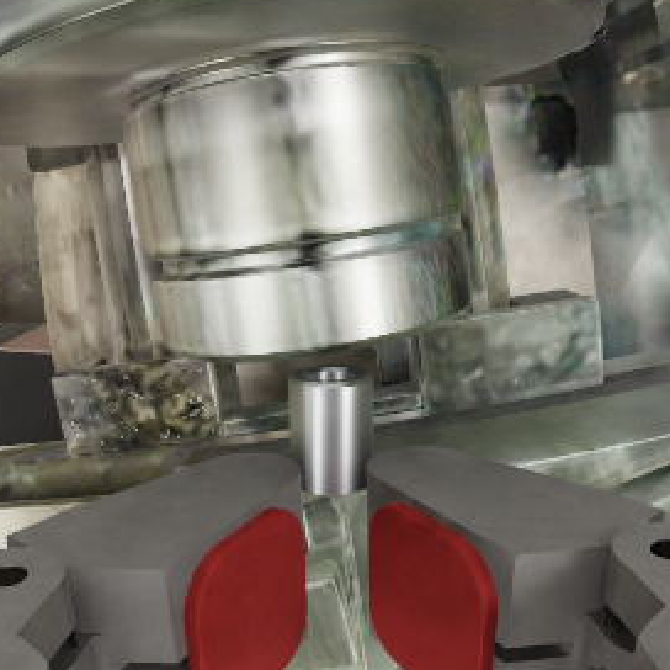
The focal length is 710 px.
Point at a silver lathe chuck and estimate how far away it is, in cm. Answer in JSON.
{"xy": [267, 245], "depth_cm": 12.2}
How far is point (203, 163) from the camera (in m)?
0.12
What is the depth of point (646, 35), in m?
0.36
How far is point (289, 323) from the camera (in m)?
0.12
